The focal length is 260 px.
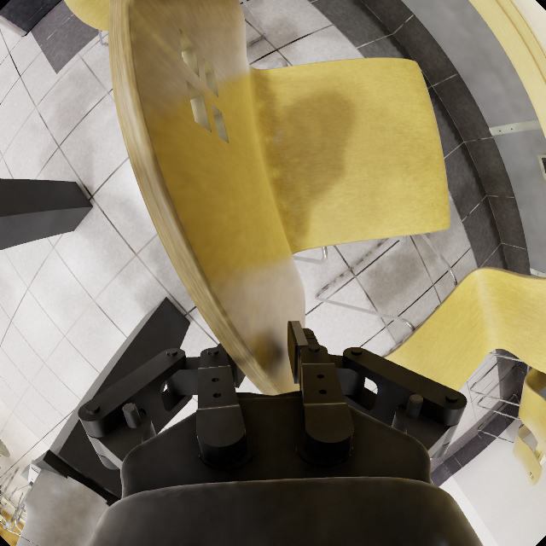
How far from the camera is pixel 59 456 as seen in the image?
23.6 centimetres

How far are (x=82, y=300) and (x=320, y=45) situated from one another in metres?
1.43

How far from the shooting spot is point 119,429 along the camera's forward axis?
2.56 inches

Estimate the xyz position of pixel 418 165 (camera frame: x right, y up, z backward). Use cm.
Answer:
(29.9, 22.0, -44.9)

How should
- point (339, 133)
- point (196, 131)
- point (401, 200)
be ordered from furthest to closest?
point (401, 200) → point (339, 133) → point (196, 131)

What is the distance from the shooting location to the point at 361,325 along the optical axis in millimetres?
1058

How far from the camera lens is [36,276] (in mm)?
847

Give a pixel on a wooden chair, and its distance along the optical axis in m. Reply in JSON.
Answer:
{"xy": [199, 155], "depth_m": 0.105}

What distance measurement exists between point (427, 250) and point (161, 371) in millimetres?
1171

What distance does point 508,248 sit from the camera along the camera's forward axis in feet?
3.33

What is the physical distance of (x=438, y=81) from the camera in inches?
29.70

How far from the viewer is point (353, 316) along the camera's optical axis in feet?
3.42

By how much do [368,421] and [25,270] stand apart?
1415mm

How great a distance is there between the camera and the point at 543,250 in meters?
0.75

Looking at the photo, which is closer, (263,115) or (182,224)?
(182,224)

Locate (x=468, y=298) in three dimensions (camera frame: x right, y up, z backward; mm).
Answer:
(548, -70, -586)

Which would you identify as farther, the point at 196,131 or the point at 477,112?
the point at 477,112

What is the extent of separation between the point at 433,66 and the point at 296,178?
972 millimetres
